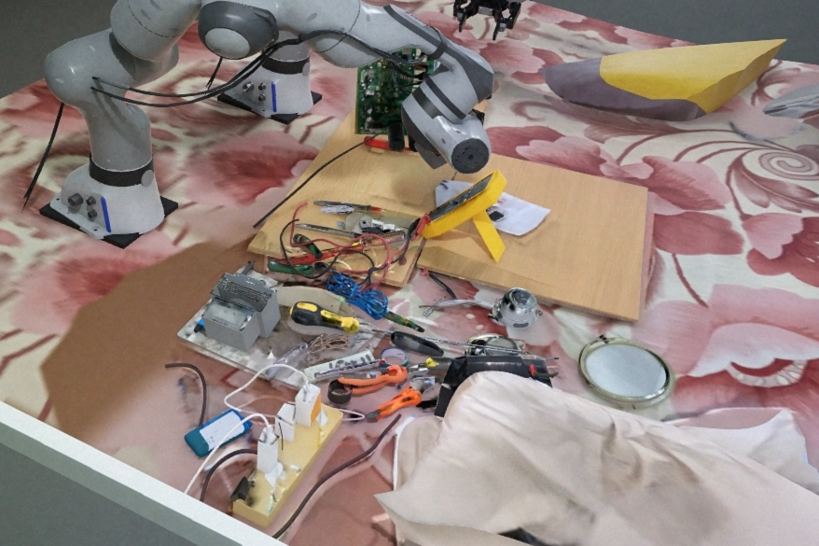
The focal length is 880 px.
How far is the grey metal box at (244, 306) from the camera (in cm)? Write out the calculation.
Real size ≈ 12.2 cm
Endpoints: (229, 346), (255, 279)
Size in pixels = √((255 - 229)² + (346 - 279)²) = 72 px
Distance = focal length × real size / size in pixels = 880 × 12.2 / 72 = 149.1 cm
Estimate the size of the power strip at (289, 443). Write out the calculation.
Real size ≈ 21.7 cm
Endpoints: (240, 516), (320, 399)
Size in pixels = √((320 - 240)² + (516 - 399)²) = 142 px
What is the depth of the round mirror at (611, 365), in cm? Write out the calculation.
Real size ≈ 16.1 cm
Endpoints: (579, 355), (668, 385)
Size in pixels = √((668 - 579)² + (385 - 355)²) = 94 px
Distance = focal length × real size / size in pixels = 880 × 16.1 / 94 = 150.7 cm
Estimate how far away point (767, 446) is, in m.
1.40
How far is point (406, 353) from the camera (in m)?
1.51
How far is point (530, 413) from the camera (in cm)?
130.0
